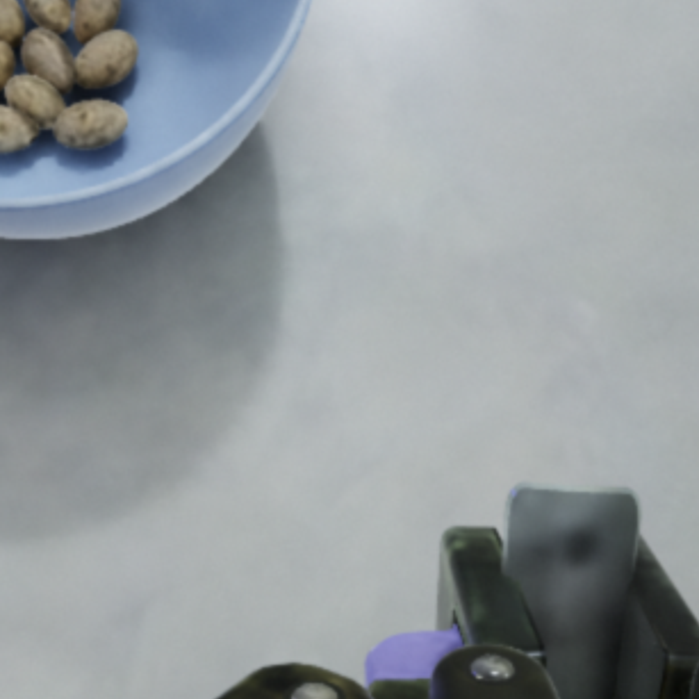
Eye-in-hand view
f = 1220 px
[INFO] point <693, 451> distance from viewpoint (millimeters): 357
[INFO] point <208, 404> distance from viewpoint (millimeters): 351
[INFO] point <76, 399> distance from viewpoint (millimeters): 349
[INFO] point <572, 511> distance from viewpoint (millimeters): 146
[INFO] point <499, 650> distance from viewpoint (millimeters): 125
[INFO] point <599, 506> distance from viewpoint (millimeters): 146
